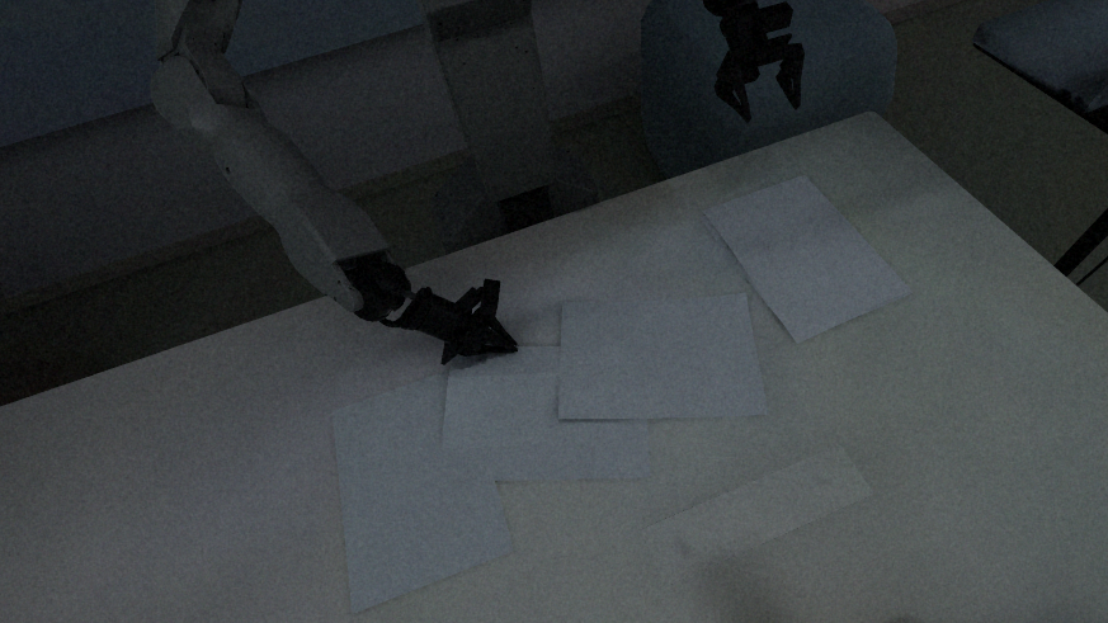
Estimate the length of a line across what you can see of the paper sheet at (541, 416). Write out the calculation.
Actual span ≈ 20.5 cm
Endpoints: (540, 346), (543, 479)
Span in the image = √((543 − 540)² + (479 − 346)²) = 133 px
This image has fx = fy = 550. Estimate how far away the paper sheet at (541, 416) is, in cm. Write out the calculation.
Distance from the camera = focal length × actual span / span in the image = 550 × 20.5 / 133 = 84.8 cm
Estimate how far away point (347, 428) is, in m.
0.829
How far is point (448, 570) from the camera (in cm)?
70.3
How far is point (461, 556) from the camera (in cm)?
71.1
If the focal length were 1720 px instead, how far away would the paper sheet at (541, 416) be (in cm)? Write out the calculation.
Distance from the camera = focal length × actual span / span in the image = 1720 × 20.5 / 133 = 265.1 cm
